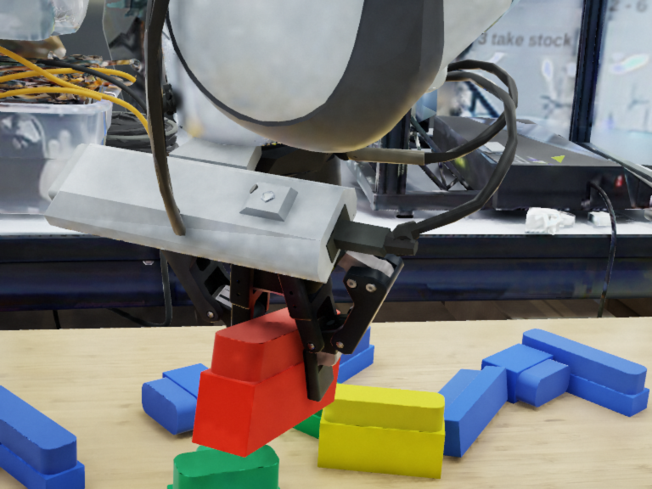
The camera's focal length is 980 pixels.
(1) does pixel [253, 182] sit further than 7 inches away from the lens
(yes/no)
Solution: Yes
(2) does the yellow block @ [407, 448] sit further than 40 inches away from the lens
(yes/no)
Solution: No
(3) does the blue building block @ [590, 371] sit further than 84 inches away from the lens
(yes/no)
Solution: No
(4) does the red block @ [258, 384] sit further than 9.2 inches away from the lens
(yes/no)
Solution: Yes
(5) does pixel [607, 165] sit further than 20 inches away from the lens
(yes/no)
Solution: Yes
